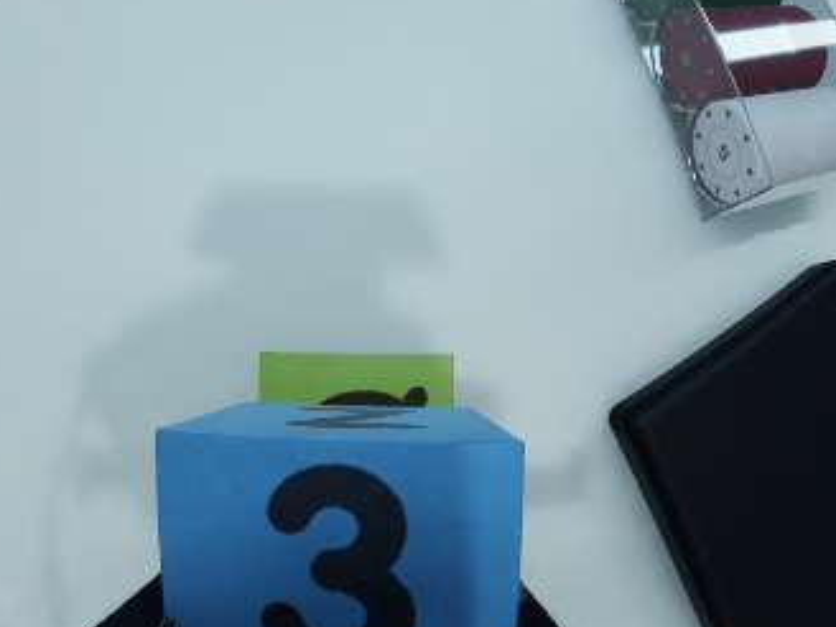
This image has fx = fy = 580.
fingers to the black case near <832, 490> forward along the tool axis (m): 0.05
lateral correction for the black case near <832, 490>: right
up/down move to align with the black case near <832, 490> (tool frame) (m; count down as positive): 0.06
